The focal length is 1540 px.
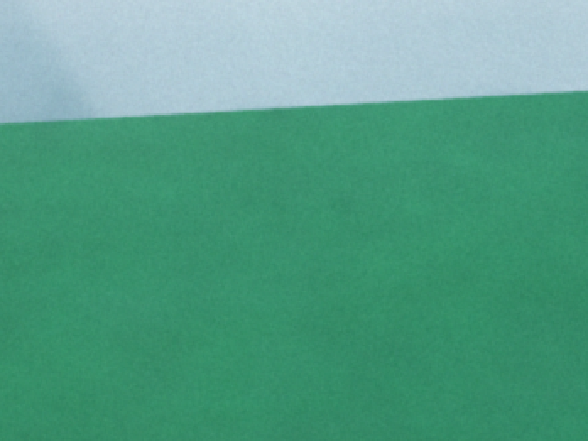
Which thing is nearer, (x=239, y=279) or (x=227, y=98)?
(x=239, y=279)

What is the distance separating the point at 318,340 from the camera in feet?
0.354

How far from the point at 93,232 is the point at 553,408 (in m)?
0.038

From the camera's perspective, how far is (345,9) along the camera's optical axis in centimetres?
25.7

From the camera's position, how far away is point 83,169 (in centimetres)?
12.5

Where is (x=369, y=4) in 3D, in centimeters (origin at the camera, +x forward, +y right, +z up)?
(25.7, 1.2, 3.6)

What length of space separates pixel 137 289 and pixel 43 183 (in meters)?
0.016

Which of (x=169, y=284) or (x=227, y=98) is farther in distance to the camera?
(x=227, y=98)

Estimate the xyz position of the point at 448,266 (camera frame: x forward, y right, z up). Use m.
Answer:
(0.115, 0.011, -0.003)

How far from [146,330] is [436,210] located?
0.026m

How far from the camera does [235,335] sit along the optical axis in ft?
0.355

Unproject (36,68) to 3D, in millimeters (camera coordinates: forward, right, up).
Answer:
(254, -43, 25)

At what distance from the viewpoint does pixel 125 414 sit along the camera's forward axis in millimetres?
101

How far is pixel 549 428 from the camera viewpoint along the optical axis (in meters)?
0.101

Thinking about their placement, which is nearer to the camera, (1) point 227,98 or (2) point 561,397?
(2) point 561,397

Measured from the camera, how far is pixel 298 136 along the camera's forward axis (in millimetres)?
129

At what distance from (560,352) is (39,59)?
163mm

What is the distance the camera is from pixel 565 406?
103mm

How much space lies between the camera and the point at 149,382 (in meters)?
0.104

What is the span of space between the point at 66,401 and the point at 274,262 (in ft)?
0.068
